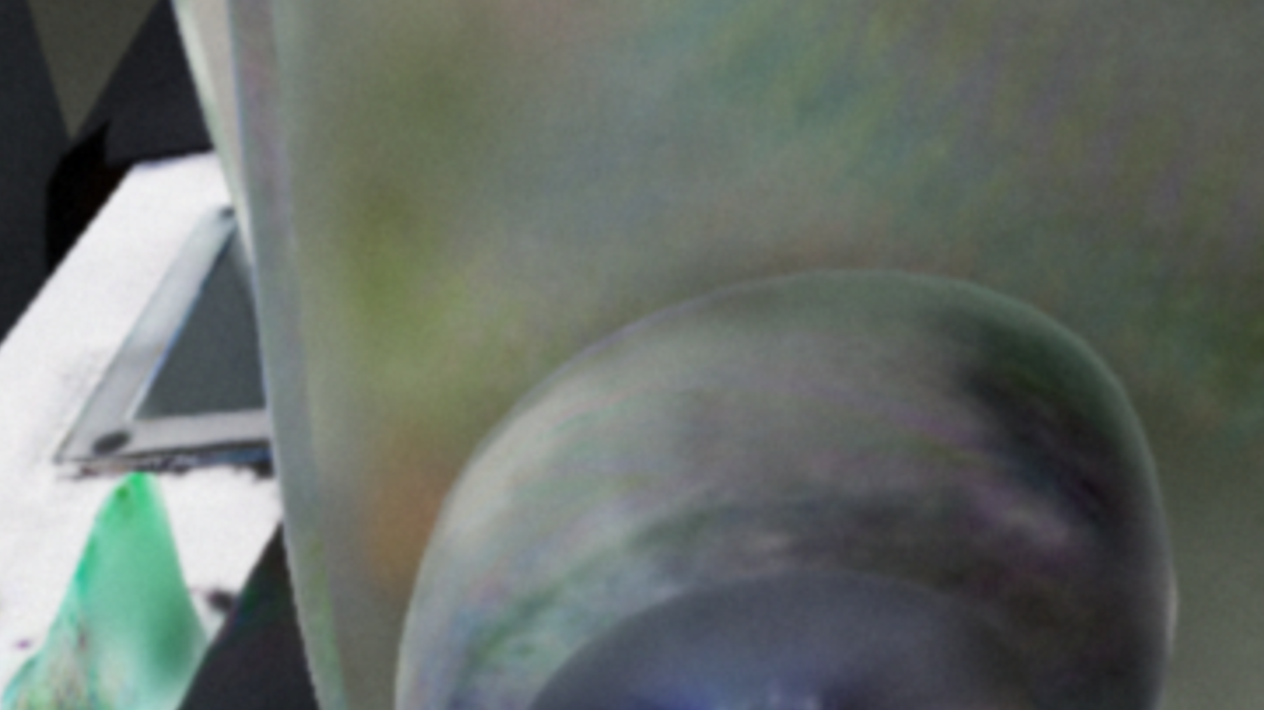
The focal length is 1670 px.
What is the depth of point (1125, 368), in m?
0.166
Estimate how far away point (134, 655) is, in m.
0.265
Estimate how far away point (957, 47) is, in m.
0.146
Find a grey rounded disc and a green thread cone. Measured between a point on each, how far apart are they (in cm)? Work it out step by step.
Grey rounded disc: at (915, 529), depth ≈ 13.8 cm
Green thread cone: at (120, 606), depth ≈ 26.0 cm
Gap in the image plane ≈ 9.5 cm
Depth gap = 26.0 − 13.8 = 12.2 cm
Distance = √(gap in the image plane² + depth gap²) = √(9.5² + 12.2²) = 15.5 cm
